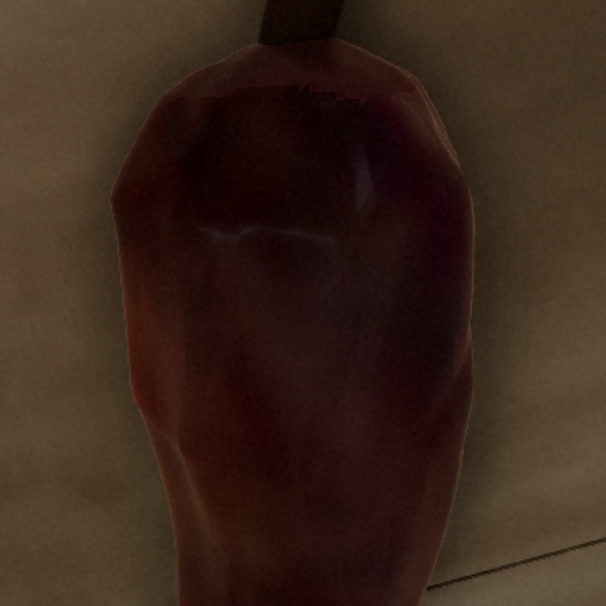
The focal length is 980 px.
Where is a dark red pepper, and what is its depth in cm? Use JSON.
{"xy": [256, 200], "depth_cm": 11.4}
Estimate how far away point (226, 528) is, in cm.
13.3
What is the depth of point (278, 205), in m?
0.11
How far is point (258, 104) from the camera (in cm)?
11.4
